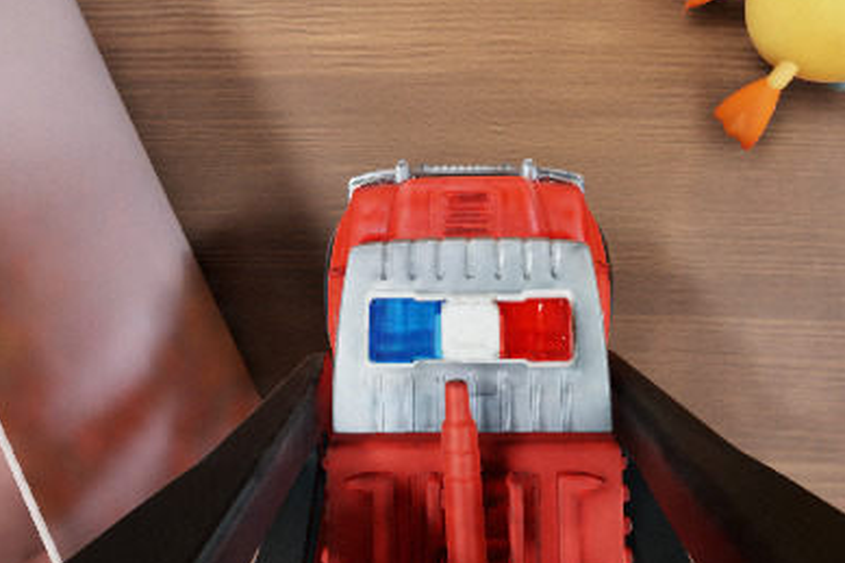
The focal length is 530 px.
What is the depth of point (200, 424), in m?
0.137
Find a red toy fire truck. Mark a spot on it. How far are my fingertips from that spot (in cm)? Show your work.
Where the fingertips would meet: at (469, 382), depth ≈ 9.9 cm
Red toy fire truck: at (437, 281), depth ≈ 7.8 cm
Ahead = object depth - fingertip depth = 7.8 - 9.9 = -2.1 cm
Right of the fingertips ≈ -0.6 cm
Down from the fingertips ≈ -2.0 cm
Total distance = √(ahead² + right² + down²) = √((-2.1)² + (-0.6)² + (-2.0)²) = 3.0 cm
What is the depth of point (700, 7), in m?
0.177
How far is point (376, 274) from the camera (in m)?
0.079
